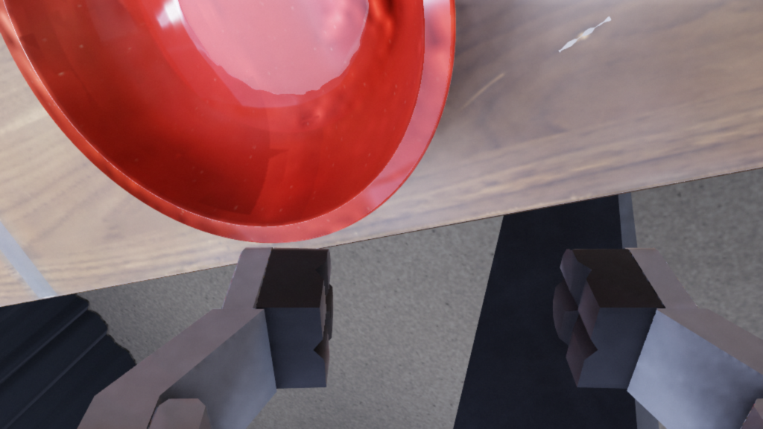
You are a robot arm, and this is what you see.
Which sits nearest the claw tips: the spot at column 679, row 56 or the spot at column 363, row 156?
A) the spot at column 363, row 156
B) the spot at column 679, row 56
A)
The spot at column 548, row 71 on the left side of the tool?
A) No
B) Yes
A)
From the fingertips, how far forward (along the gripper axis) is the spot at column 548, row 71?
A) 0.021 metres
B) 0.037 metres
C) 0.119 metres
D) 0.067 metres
C)
